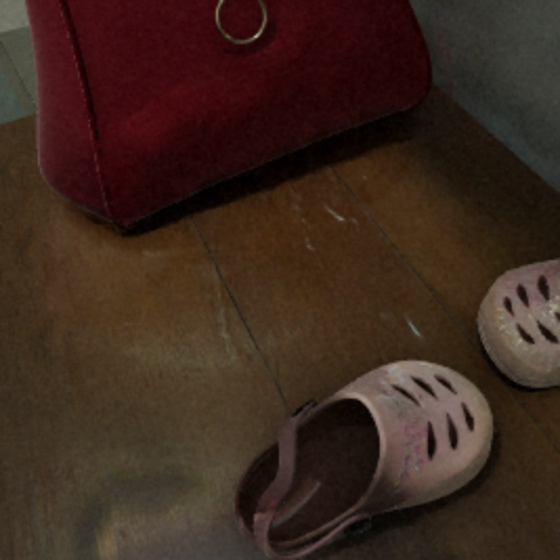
The longest visible dimension of the pink foam clog at x=282, y=512 is 6.0 inches.
Relative to the camera, the pink foam clog at x=282, y=512 sits at a depth of 12.1 inches.
